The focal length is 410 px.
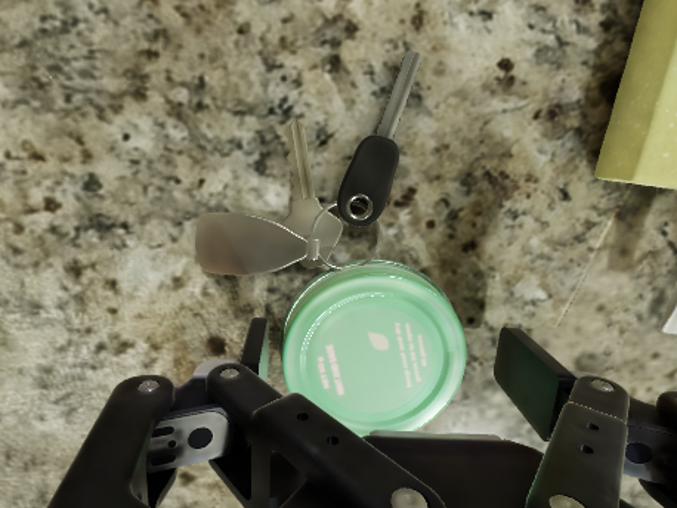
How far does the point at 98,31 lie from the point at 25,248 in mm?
85

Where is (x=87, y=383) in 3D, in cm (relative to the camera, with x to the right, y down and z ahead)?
(-10.5, 5.4, 16.7)

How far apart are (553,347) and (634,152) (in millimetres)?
81

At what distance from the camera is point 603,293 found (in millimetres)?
174

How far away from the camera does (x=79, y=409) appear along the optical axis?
0.556 feet

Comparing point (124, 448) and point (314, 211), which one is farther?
point (314, 211)

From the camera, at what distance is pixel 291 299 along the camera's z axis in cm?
16.5

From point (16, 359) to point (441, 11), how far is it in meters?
0.210

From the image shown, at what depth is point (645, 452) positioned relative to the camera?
0.364ft

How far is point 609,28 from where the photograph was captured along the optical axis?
0.490 feet

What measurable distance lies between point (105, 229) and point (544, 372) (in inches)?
6.26

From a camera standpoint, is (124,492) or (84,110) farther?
(84,110)

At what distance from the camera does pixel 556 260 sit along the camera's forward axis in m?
0.169

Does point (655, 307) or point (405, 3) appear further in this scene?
point (655, 307)

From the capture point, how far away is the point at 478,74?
149mm

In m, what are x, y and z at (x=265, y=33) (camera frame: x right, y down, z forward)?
(-0.026, -0.076, 0.140)

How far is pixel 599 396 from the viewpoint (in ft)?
0.359

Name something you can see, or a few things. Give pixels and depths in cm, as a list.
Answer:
- keys (253, 239): 15.3 cm
